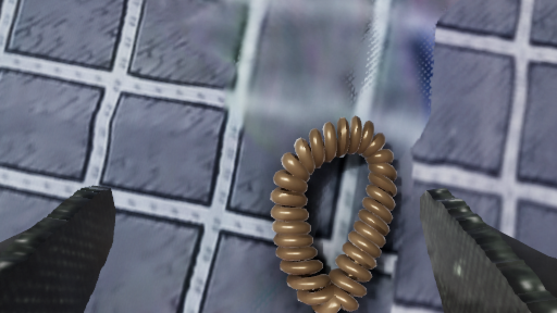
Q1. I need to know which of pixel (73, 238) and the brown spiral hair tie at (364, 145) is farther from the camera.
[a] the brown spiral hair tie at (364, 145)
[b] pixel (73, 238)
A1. a

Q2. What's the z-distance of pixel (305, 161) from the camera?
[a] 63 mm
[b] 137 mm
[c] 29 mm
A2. b

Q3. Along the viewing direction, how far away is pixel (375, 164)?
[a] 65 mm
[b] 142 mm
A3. b

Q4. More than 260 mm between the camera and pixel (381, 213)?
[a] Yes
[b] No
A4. b

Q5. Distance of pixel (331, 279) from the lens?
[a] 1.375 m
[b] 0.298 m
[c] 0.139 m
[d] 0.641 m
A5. c

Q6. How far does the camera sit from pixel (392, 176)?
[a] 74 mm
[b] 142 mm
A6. b

